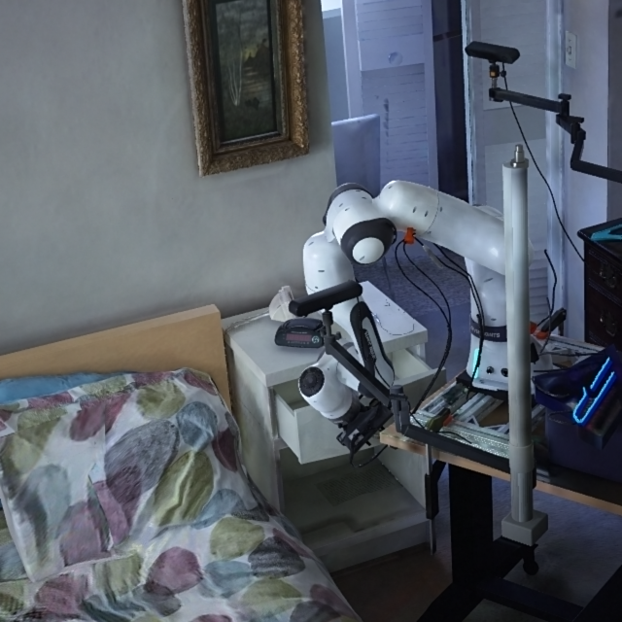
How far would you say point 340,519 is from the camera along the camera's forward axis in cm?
409.5

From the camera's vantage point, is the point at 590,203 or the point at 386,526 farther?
the point at 590,203

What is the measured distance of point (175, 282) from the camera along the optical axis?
156.03 inches

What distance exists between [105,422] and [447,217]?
40.20 inches

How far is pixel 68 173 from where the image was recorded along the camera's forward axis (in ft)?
12.21

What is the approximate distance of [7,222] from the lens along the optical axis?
3707 millimetres

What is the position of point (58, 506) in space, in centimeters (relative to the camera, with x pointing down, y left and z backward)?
(46.2, 59.5, -349.0)

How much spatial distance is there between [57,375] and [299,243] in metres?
0.77

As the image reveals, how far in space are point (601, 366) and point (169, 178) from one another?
1278mm

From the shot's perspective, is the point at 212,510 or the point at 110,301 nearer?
the point at 212,510

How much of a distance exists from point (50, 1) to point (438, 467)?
143.5 centimetres

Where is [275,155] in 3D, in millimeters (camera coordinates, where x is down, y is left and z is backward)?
(-409, 93, -3878)

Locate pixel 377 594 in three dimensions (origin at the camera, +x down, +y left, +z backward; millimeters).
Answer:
(764, -180, -3989)

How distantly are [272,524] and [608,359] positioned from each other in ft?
3.15

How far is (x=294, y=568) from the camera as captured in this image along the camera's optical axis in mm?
3431

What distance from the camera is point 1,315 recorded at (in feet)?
12.47

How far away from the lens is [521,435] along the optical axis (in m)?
2.86

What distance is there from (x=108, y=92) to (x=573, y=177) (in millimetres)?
1613

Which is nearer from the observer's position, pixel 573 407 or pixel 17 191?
pixel 573 407

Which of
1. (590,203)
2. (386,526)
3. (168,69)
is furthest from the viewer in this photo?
(590,203)

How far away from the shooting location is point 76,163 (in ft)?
12.20

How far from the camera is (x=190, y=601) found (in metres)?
3.36

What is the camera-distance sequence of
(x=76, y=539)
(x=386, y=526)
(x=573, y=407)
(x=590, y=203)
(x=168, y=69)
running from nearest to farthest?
(x=573, y=407), (x=76, y=539), (x=168, y=69), (x=386, y=526), (x=590, y=203)
